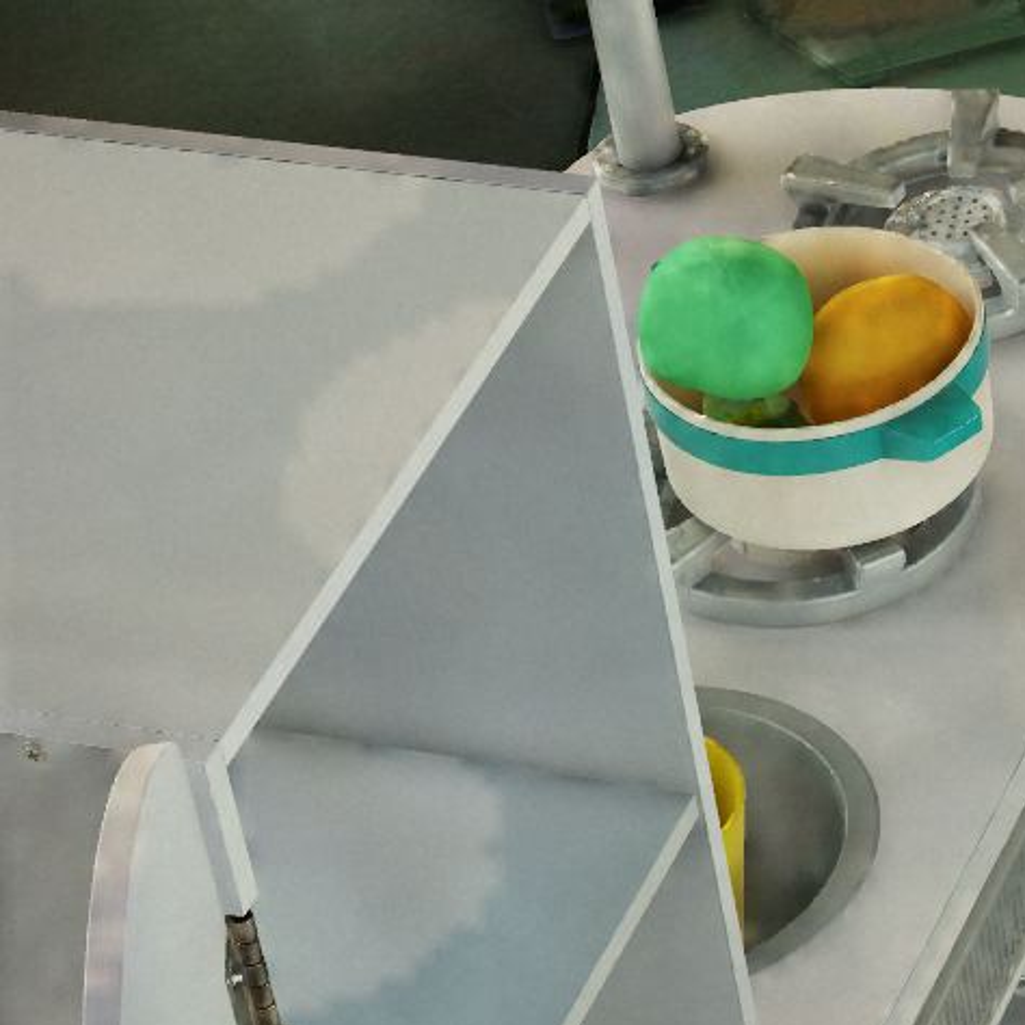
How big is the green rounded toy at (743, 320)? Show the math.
Actual size ≈ 6.1 cm
Opposite edges: (642, 295), (812, 338)
Apparent size = √((812 - 642)² + (338 - 295)²) = 175 px
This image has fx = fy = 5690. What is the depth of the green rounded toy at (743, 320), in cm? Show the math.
Depth = focal length · actual size / apparent size = 5690 · 6.1 / 175 = 198.3 cm
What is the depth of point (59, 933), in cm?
146.4
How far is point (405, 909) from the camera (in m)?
1.688
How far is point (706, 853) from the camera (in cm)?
172.7
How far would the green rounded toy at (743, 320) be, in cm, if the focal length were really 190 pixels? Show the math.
Depth = focal length · actual size / apparent size = 190 · 6.1 / 175 = 6.6 cm
